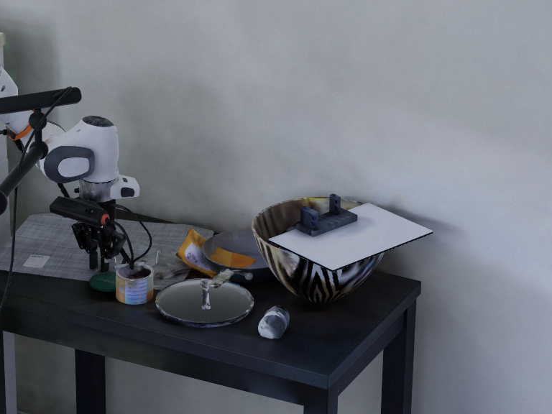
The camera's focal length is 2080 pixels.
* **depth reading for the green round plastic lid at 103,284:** 4.6 m
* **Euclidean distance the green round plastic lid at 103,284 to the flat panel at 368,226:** 0.6 m
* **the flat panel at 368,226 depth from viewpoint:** 4.5 m
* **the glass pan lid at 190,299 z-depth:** 4.5 m
